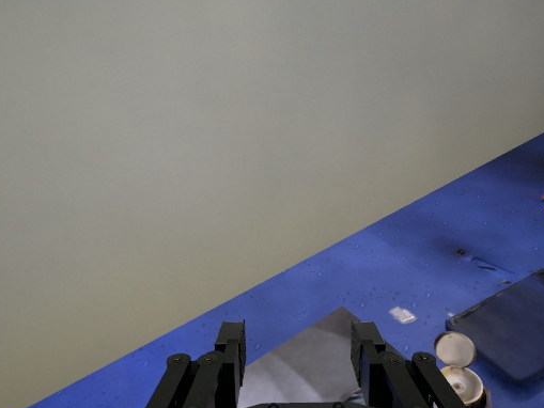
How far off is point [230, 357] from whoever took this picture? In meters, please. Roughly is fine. 0.13 m.
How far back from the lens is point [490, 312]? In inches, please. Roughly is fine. 19 in.
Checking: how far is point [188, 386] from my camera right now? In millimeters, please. 129 mm.
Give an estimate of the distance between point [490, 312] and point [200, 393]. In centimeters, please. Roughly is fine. 47 cm.
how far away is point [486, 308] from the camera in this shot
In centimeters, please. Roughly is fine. 49 cm.
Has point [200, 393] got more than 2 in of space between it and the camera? Yes.
